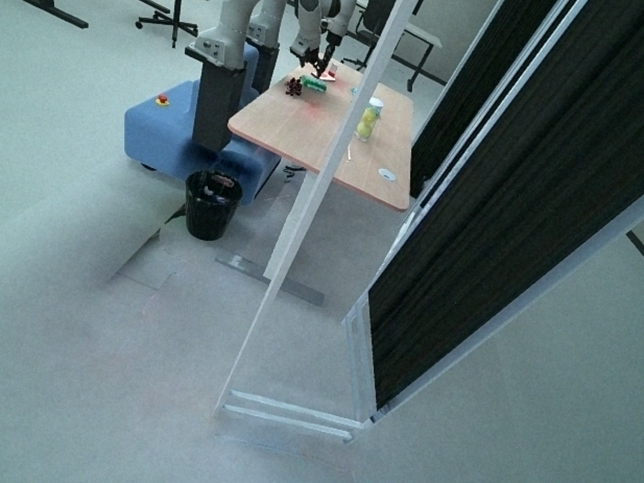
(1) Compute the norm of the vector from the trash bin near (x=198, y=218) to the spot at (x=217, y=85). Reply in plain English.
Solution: The distance is about 0.59 m.
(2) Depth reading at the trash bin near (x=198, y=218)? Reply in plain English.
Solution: Its depth is about 1.59 m.
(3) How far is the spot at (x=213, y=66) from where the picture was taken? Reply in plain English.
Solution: Estimated at 1.42 m.
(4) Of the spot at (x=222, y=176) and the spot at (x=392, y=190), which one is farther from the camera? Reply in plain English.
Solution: The spot at (x=222, y=176) is further.
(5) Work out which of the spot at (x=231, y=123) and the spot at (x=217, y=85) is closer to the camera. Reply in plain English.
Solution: The spot at (x=231, y=123) is nearer the lens.
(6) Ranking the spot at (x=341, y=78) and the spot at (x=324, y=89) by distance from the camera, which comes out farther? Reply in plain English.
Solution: I'd go with the spot at (x=341, y=78).
